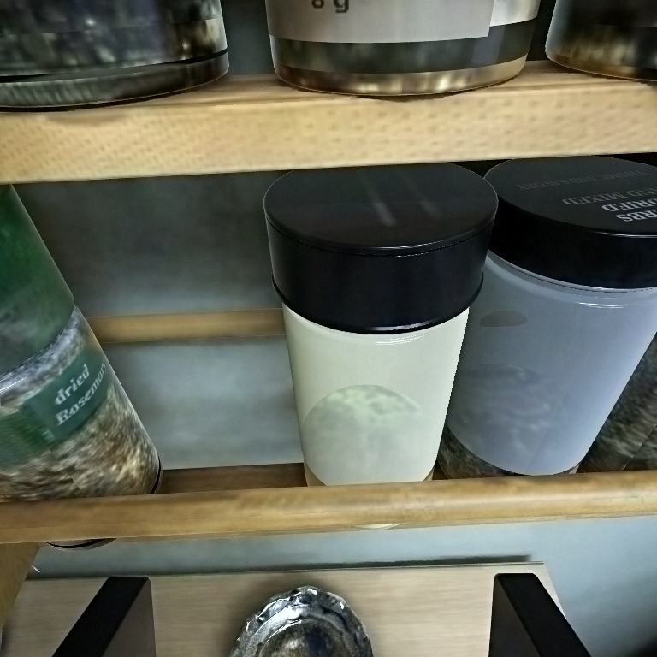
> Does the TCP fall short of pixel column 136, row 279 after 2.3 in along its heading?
yep
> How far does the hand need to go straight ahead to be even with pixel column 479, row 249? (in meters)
Estimated 0.006 m.
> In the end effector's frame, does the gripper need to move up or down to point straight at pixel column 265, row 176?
Move the gripper up.
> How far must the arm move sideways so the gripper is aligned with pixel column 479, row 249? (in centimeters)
3.0 cm right, approximately.
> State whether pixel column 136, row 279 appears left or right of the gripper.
Easy: left.
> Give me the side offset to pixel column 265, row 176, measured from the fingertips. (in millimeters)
My estimate is 19 mm left.
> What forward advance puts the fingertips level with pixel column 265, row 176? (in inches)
2.6 in forward.
